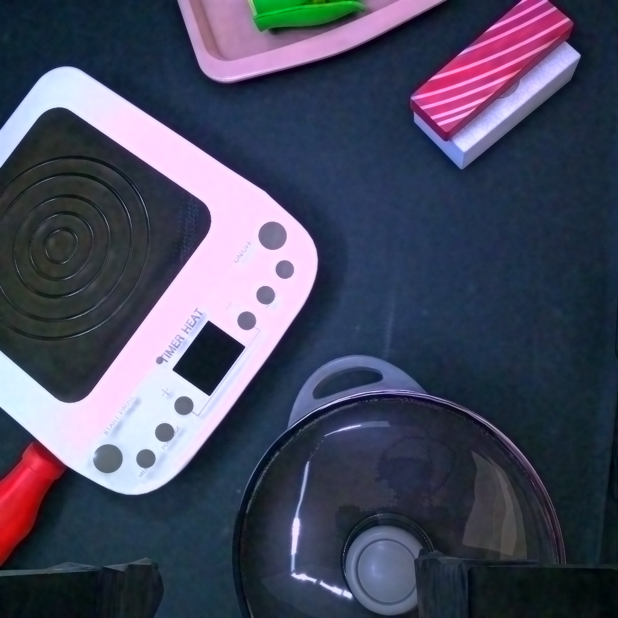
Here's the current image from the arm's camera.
the toy induction stove vertical displacement from TCP boresight, wrist camera: up: 5 centimeters
Vertical end effector aim correction toward the striped block (wrist cam): up
the striped block left-right offset relative to the gripper: right: 8 centimeters
L/R of the toy induction stove w.r.t. gripper: left
fingertip-to-point at column 110, row 553 lateral offset: left: 9 centimeters
fingertips to the striped block along approach axis: 16 centimeters
